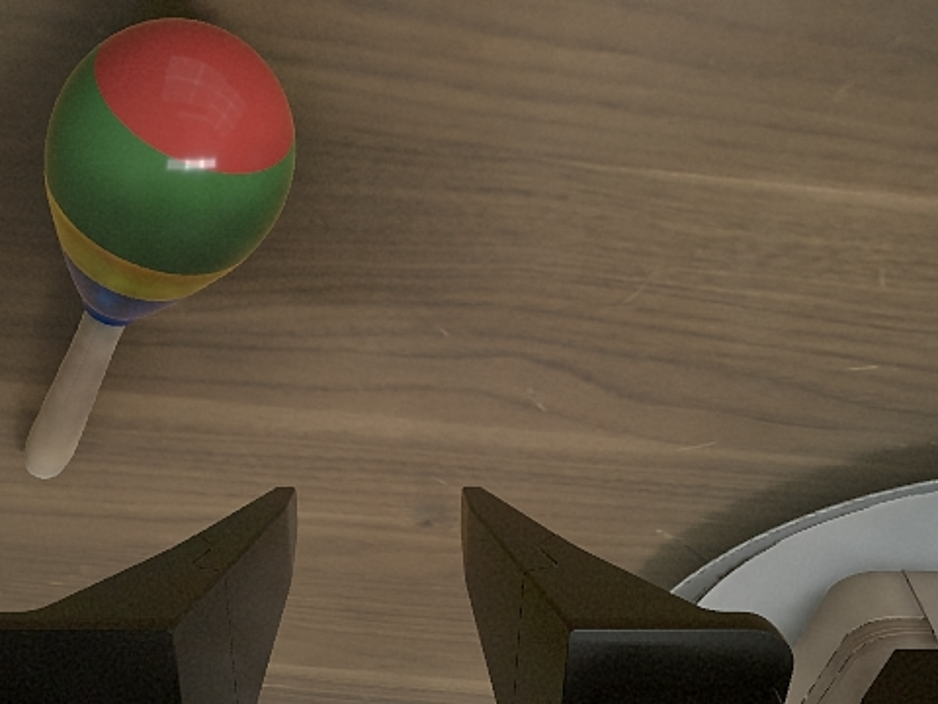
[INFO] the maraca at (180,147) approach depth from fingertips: 3 centimeters.
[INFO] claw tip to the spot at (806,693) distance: 29 centimeters.
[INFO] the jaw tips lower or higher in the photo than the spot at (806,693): Higher.
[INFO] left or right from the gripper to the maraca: Left.
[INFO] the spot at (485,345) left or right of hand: Right.
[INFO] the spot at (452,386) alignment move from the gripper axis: Right 2 centimeters, then down 3 centimeters.
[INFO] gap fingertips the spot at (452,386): 12 centimeters.
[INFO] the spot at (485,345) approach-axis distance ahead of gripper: 11 centimeters.
